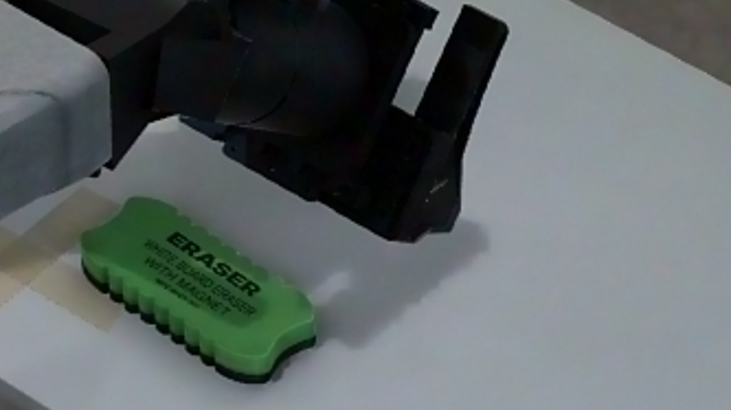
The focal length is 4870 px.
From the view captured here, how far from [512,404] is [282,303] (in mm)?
124

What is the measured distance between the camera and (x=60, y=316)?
2.40 m

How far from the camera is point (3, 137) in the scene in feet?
5.88

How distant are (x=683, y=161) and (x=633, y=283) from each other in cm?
9.2

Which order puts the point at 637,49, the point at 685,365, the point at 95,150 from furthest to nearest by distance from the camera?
the point at 637,49 > the point at 685,365 > the point at 95,150

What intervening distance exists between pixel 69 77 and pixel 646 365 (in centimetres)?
63.7

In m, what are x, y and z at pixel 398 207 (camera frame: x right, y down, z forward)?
(0.013, 0.001, 1.996)

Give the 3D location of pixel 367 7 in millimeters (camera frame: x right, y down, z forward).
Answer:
(1, -81, 1988)

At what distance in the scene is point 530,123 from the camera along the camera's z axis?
2.50 metres

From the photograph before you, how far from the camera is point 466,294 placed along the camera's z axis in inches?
95.05

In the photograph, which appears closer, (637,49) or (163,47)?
(163,47)

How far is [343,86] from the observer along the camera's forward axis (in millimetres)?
1972

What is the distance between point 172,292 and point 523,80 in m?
0.25

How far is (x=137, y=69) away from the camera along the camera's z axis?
183.5 centimetres

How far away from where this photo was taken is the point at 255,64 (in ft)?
6.27

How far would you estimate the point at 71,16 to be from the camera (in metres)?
1.83

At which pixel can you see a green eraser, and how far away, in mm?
(194, 303), 2384 mm
